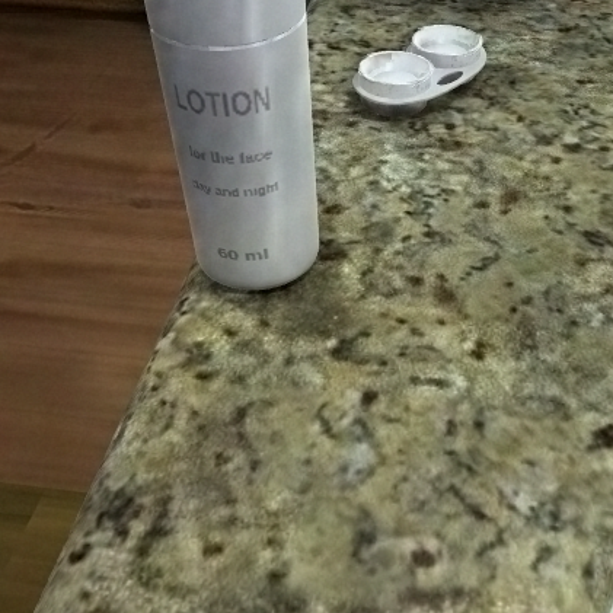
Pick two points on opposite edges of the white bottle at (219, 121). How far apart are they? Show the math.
Physical size ≈ 3.5 cm
Opposite edges: (169, 124), (311, 116)
Size in the image = sqrt((311 - 169)^2 + (124 - 116)^2) = 142 px
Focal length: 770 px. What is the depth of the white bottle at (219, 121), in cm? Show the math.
Distance from the camera = focal length * physical size / size in the image = 770 * 3.5 / 142 = 19.0 cm
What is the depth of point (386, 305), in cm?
21.6
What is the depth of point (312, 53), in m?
0.327
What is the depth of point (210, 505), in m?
0.170
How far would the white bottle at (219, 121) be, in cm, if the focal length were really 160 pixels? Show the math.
Distance from the camera = focal length * physical size / size in the image = 160 * 3.5 / 142 = 3.9 cm
